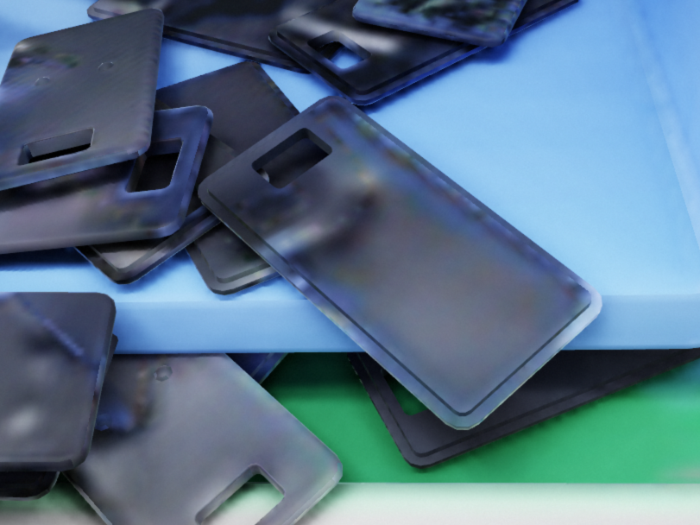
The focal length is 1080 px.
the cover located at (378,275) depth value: 17.9 cm
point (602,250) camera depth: 18.6 cm
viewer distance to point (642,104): 21.7 cm
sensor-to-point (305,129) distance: 20.0 cm
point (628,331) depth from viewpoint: 18.3 cm
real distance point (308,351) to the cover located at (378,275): 2.3 cm
